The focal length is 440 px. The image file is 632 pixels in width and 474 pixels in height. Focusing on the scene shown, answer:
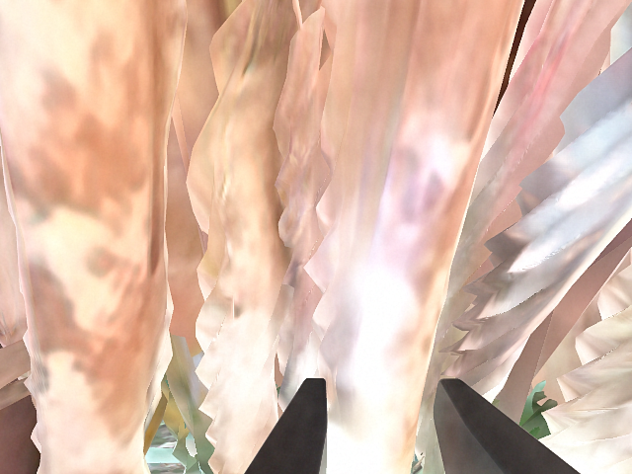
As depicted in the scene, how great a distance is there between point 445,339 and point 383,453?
2.7 cm

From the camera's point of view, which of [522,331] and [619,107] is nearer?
[619,107]

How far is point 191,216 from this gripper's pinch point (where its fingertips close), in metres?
0.07

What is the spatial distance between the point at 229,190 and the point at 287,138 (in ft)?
0.04

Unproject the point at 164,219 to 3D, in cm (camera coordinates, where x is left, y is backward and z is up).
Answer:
(2.3, -6.7, 0.3)

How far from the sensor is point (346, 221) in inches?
2.46

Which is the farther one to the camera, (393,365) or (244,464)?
(244,464)

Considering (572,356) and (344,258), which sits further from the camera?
(572,356)

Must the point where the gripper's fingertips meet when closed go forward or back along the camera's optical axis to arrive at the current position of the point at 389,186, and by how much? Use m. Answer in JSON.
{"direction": "back", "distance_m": 0.033}

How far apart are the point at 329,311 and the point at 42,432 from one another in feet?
0.18

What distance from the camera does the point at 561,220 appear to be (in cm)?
6.5

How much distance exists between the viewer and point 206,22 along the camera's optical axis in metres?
0.06

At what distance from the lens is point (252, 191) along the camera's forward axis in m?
0.07

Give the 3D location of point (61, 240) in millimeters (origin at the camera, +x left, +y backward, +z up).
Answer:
(30, -52, 0)

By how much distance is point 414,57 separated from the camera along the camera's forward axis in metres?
0.05

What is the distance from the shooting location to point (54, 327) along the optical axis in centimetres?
6.0

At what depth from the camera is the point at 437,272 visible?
0.06 metres

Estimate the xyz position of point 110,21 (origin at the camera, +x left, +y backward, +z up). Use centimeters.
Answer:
(1.9, -4.2, 2.0)

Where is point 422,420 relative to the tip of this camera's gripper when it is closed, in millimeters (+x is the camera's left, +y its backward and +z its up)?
(-14, -26, -17)

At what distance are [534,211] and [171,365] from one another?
0.425 feet

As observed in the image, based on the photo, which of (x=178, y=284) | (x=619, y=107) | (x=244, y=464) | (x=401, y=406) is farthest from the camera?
(x=178, y=284)

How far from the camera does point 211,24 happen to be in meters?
0.06

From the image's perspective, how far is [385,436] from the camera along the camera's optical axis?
8.3 centimetres

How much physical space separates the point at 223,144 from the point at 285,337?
47mm

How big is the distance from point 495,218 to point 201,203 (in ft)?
0.17

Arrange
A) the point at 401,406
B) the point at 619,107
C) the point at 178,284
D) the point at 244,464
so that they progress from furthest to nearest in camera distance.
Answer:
the point at 178,284, the point at 244,464, the point at 401,406, the point at 619,107

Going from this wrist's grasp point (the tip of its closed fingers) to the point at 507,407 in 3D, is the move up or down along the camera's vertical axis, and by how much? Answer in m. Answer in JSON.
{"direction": "down", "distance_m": 0.021}
